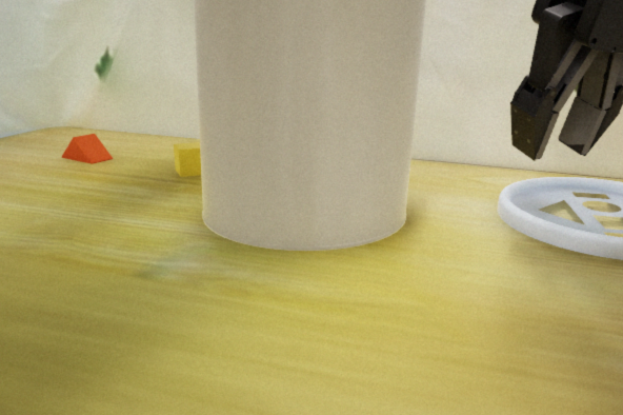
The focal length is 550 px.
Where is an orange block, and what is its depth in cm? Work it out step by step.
Pixel: (83, 153)
Edges: (63, 154), (104, 146)
Size in pixels = √((104 − 63)² + (154 − 146)²) = 42 px
Actual size ≈ 4.9 cm
Distance from the camera = focal length × actual size / size in pixels = 550 × 4.9 / 42 = 64.2 cm
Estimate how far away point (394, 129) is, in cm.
42.4
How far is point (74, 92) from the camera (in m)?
0.817
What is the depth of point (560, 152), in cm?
67.2
